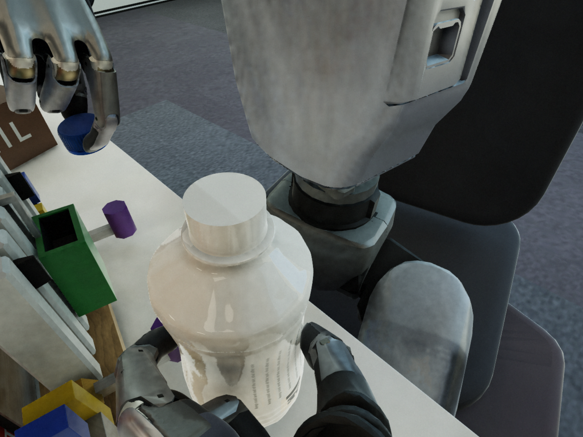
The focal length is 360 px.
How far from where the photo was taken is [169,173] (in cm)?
175.5

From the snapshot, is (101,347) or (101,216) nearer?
(101,347)

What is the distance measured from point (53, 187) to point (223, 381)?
395mm

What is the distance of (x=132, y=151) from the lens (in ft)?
6.281

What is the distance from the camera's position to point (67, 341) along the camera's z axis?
0.190 meters

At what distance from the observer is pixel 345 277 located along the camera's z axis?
14.70 inches

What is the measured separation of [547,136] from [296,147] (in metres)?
0.406

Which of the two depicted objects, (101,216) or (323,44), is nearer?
(323,44)

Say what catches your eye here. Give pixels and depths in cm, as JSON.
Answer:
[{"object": "bottle", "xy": [257, 260], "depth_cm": 12.3}, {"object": "green rectangular container", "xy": [69, 257], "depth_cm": 20.6}]

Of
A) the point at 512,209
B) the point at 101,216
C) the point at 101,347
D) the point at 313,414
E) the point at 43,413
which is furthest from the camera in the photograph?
the point at 512,209

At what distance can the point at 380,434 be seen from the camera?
0.096m

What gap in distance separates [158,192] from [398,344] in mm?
301

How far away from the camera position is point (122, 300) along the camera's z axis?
30.7 cm

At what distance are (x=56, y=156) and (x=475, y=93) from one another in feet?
1.908

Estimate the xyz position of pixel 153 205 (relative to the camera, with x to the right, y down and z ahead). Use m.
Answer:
(-0.152, -0.014, 0.398)

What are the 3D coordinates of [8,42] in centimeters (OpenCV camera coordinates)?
(-14.3, -8.9, 18.2)

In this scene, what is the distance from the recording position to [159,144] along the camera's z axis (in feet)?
6.438

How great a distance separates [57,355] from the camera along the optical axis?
191 mm
